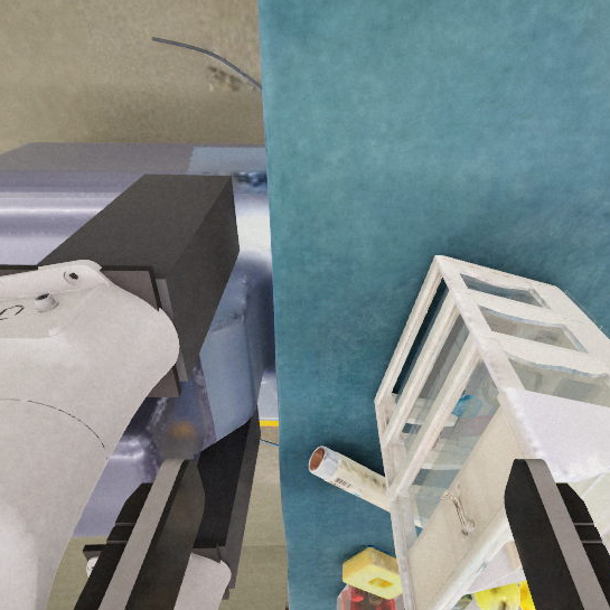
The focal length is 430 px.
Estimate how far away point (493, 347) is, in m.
0.31
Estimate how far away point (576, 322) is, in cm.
39.4
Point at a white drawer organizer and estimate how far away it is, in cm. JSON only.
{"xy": [517, 364], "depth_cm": 32.3}
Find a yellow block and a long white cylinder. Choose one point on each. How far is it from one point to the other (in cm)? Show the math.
Yellow block: at (358, 568), depth ~ 69.0 cm
Long white cylinder: at (341, 477), depth ~ 55.5 cm
Offset across the image ~ 20.7 cm
Depth offset = 69.0 - 55.5 = 13.5 cm
Distance = sqrt(offset across the image**2 + depth offset**2) = sqrt(20.7**2 + 13.5**2) = 24.7 cm
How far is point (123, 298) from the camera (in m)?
0.42
